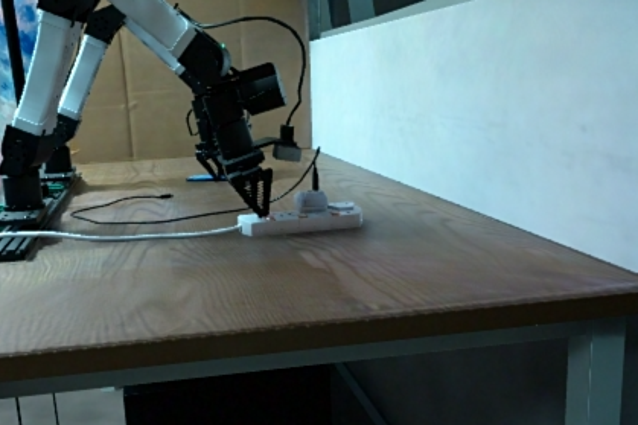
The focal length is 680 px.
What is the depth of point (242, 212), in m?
1.287
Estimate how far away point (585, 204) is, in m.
0.884
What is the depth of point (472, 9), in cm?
115.1
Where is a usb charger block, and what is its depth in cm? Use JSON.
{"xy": [305, 198], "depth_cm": 110.0}
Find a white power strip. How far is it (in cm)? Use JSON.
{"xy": [349, 217], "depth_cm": 110.1}
